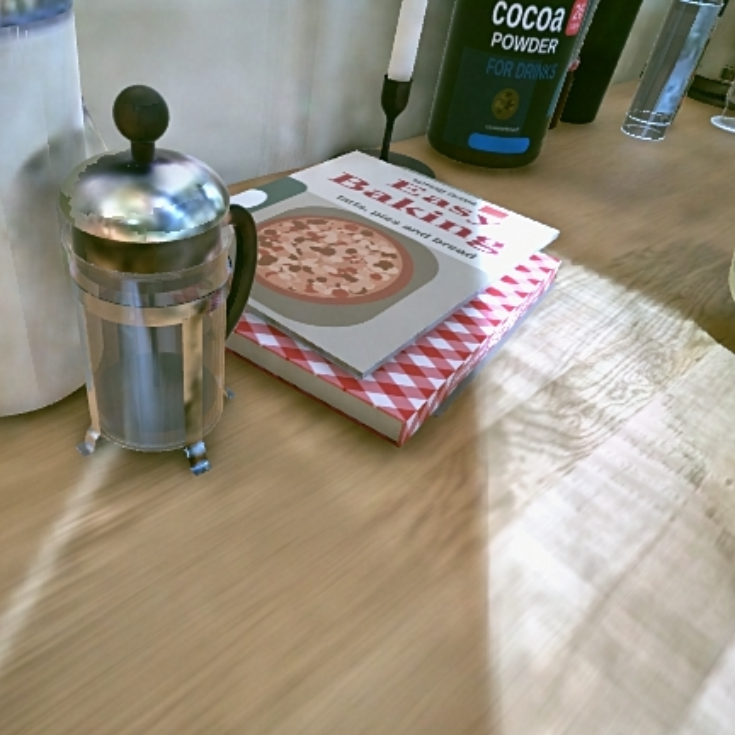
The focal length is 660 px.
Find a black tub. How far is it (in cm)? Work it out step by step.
Pixel: (524, 62)
Opposite edges: (442, 63), (561, 89)
Size in pixels = sqrt((561 - 442)^2 + (89 - 63)^2) = 122 px
Real size: about 12.4 cm
Distance from the camera = focal length * real size / size in pixels = 660 * 12.4 / 122 = 67.1 cm
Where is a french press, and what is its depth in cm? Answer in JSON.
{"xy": [170, 354], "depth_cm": 30.2}
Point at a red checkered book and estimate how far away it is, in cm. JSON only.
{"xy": [419, 370], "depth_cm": 39.8}
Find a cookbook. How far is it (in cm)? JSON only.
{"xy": [332, 244], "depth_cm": 50.0}
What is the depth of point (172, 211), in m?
0.263
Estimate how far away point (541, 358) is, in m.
0.454
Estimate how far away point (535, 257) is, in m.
0.523
